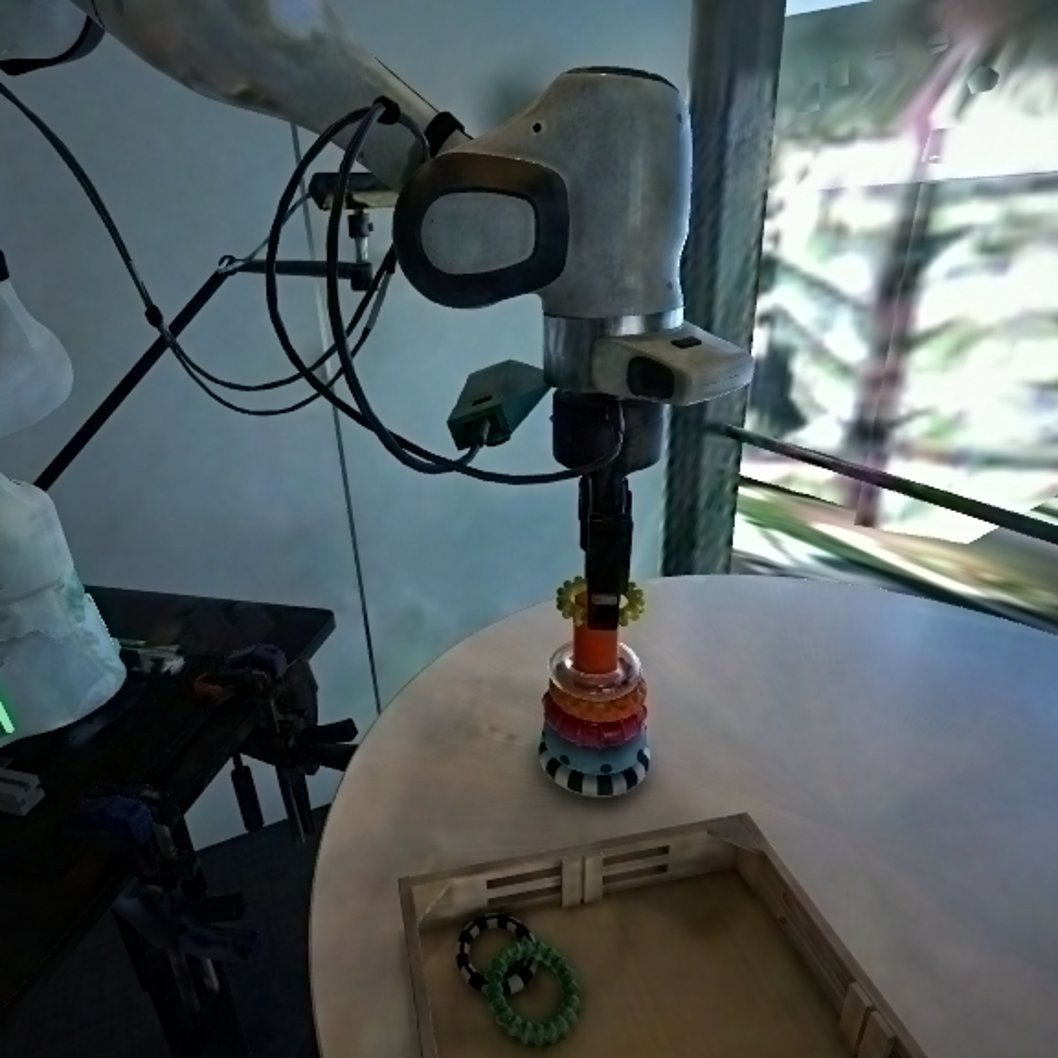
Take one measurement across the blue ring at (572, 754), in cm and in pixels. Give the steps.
Actual span ≈ 8.7 cm
Opposite edges: (547, 746), (644, 750)
Span in pixels = √((644 - 547)² + (750 - 746)²) = 97 px
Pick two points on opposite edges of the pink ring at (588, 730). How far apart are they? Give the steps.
Actual span ≈ 8.7 cm
Opposite edges: (544, 714), (640, 729)
Span in pixels = √((640 - 544)² + (729 - 714)²) = 97 px
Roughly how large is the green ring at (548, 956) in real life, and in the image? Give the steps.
Actual span ≈ 6.2 cm
Opposite edges: (496, 1018), (569, 966)
Span in pixels = √((569 - 496)² + (1018 - 966)²) = 90 px
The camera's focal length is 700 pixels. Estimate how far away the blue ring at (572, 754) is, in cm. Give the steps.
Depth = focal length × actual span / span in pixels = 700 × 8.7 / 97 = 62.8 cm
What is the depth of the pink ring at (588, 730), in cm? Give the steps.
Depth = focal length × actual span / span in pixels = 700 × 8.7 / 97 = 62.8 cm
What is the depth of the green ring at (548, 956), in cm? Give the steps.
Depth = focal length × actual span / span in pixels = 700 × 6.2 / 90 = 48.2 cm
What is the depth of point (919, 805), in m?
0.615
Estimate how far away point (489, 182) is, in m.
0.394
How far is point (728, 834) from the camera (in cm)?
53.8
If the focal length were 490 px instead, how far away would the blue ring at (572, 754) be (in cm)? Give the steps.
Depth = focal length × actual span / span in pixels = 490 × 8.7 / 97 = 43.9 cm
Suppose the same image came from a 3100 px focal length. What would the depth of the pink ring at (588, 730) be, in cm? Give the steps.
Depth = focal length × actual span / span in pixels = 3100 × 8.7 / 97 = 278.0 cm
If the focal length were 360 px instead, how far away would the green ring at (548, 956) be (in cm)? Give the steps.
Depth = focal length × actual span / span in pixels = 360 × 6.2 / 90 = 24.8 cm
